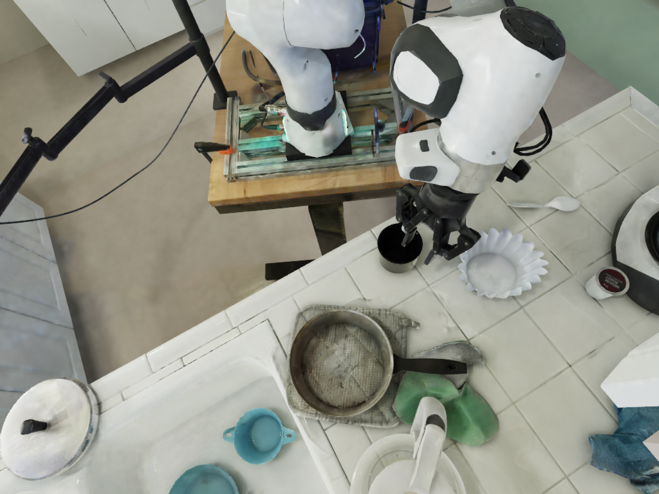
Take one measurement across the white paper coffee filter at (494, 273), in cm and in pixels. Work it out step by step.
Physical span ≈ 11.6 cm
Edges: (477, 294), (523, 241)
Span in pixels = sqrt((523 - 477)^2 + (294 - 241)^2) = 70 px
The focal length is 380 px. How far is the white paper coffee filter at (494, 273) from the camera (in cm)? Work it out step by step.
Depth = focal length * physical span / span in pixels = 380 * 11.6 / 70 = 63.0 cm
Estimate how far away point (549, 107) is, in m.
1.938
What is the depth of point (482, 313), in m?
0.645
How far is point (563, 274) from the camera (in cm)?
65.9
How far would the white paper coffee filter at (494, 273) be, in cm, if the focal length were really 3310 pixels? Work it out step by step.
Depth = focal length * physical span / span in pixels = 3310 * 11.6 / 70 = 548.5 cm
